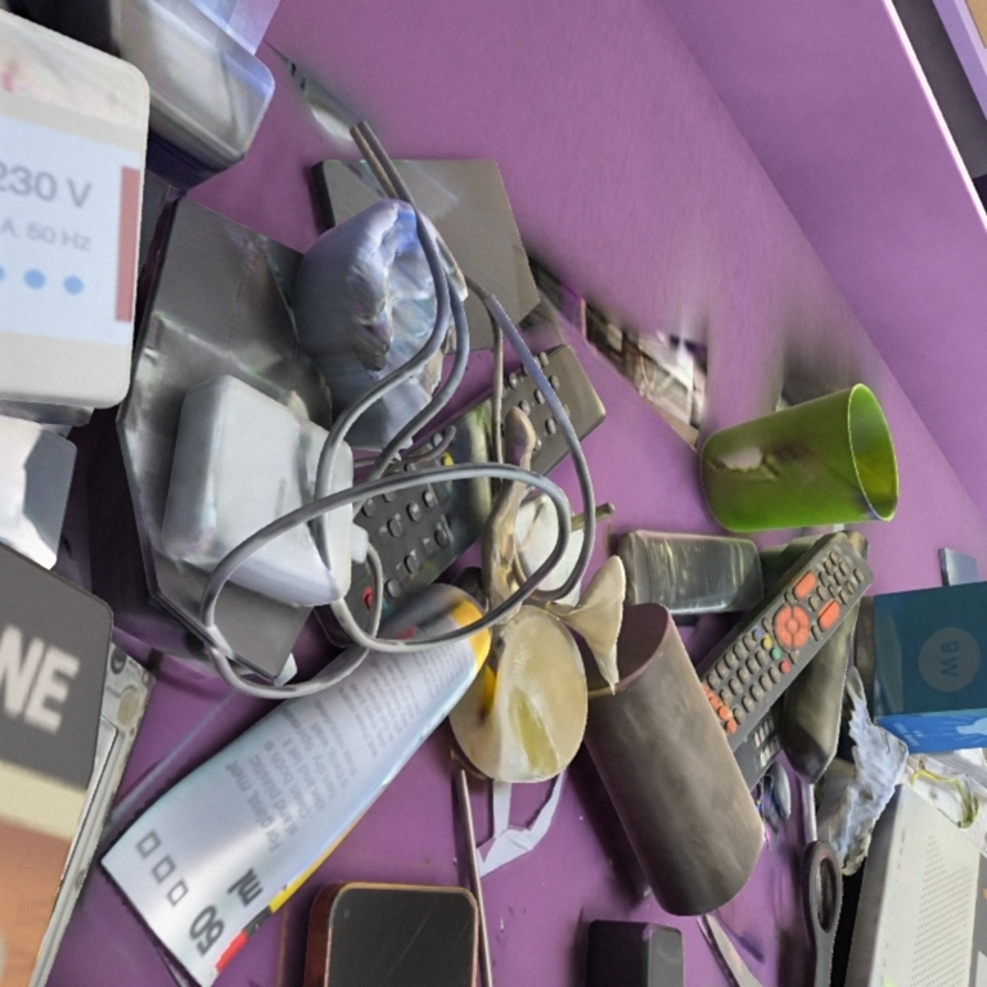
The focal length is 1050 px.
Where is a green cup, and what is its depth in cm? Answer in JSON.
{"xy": [851, 465], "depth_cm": 53.6}
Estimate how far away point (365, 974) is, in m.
0.322
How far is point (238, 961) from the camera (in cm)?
30.0
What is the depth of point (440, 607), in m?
0.356
